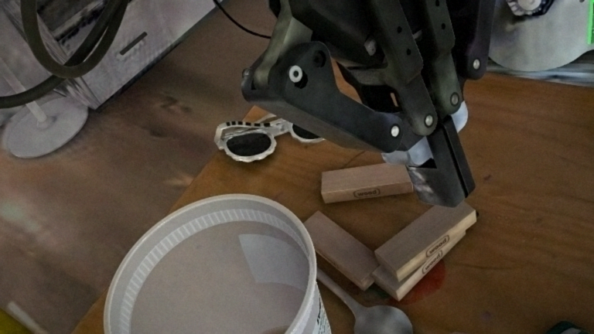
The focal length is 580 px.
> At what distance from the camera does the spoon located at <389, 315> appear? Use a full sentence.
The scene depth at the spoon located at <389, 315> is 0.409 meters.
> I'm trying to figure out if pixel <194, 141> or pixel <590, 126> is closer to the camera. Which? Use a full sentence.
Pixel <194, 141> and pixel <590, 126> differ in depth, and the closer of them is pixel <590, 126>.
> Is pixel <250, 102> located more distant from the camera compared to pixel <345, 267>? Yes or no?
no
> Find the distance between the wooden block located at <388, 176> and the camera. Use a full sentence.
In this image, the depth of the wooden block located at <388, 176> is roughly 0.481 meters.
> Assess if pixel <167, 189> is at a larger distance from the camera than pixel <498, 172>. Yes or no?
yes
> If I'm looking through this camera, how far away is pixel <93, 275>? Use a full sentence.
From the lens, pixel <93, 275> is about 1.797 meters away.
